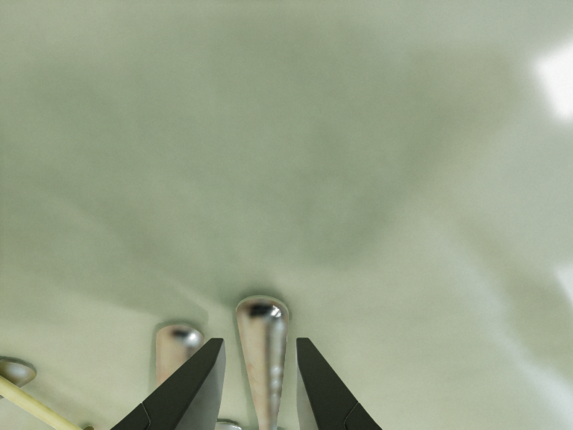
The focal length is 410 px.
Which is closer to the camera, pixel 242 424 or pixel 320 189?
pixel 320 189

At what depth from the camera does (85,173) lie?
3.53 inches

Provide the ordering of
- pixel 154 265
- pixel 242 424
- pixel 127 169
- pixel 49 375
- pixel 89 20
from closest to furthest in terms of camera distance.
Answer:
pixel 89 20
pixel 127 169
pixel 154 265
pixel 49 375
pixel 242 424

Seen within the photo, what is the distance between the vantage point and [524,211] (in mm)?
96

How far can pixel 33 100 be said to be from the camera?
7.7 cm

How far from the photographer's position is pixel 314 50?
2.75 inches

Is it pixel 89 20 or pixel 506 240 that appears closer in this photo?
pixel 89 20

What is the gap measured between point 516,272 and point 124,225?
0.104m

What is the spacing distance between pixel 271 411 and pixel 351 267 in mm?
86

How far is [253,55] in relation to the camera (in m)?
0.071

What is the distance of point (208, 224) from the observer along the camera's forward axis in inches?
3.95

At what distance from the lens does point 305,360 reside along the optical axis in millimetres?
110

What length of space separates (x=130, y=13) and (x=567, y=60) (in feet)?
0.241

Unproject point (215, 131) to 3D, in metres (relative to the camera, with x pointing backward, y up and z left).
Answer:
(-0.082, 0.017, 0.014)

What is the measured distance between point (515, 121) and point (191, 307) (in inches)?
3.89

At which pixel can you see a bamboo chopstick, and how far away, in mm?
[51, 419], 168 mm

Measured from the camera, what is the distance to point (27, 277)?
0.383 ft

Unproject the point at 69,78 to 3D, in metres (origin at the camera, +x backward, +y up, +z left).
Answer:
(-0.074, 0.025, 0.039)
